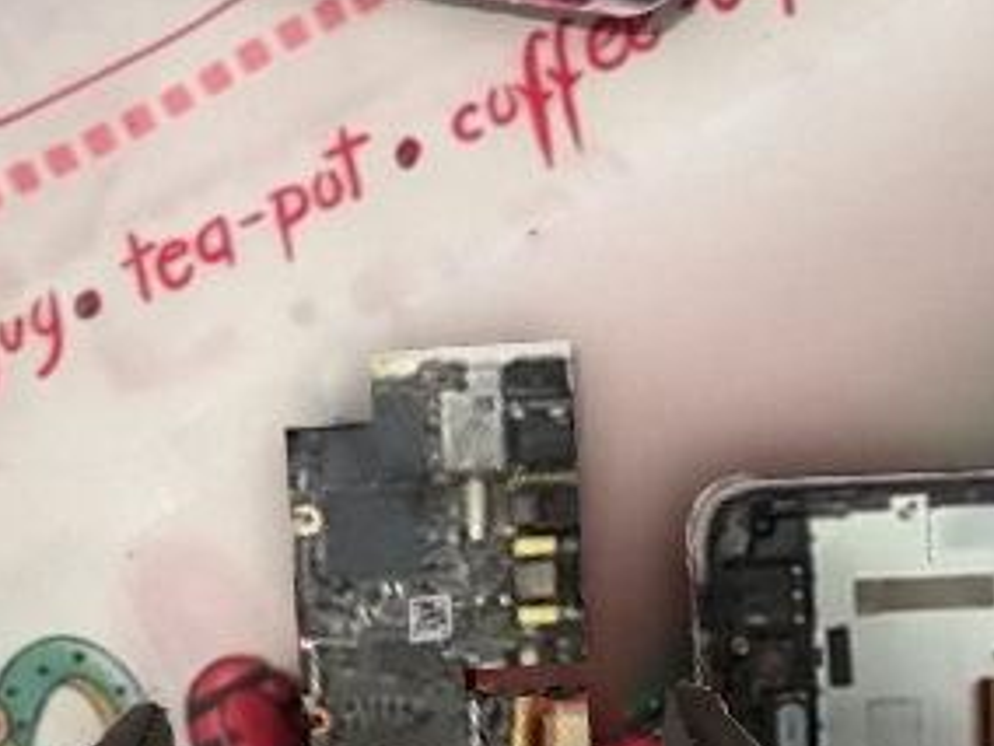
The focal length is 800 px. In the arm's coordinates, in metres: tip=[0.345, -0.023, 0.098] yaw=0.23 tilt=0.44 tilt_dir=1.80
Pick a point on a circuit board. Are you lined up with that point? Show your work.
Circuit board: pixel (439, 541)
Going straight down, the gripper lands at: (422, 646)
Gap right in the image ≈ 0.003 m
Gap up in the image ≈ 0.016 m
Image right, in the arm's axes = (cos(yaw), sin(yaw)) = (cos(0.23), sin(0.23)) = (0.974, 0.228)
Image up, in the arm's axes = (-sin(yaw), cos(yaw)) = (-0.228, 0.974)
Move = gap right * image right + gap up * image up = 0.003 * (0.974, 0.228) + 0.016 * (-0.228, 0.974) = (-0.001, 0.016) m
New position = tip + move = (0.345, -0.023) + (-0.001, 0.016) = (0.344, -0.007) m
Distance to move = sqrt((-0.001)^2 + 0.016^2) = 0.016 m
Lined up (within 0.02 m)? 0.016 < 0.02, so yes
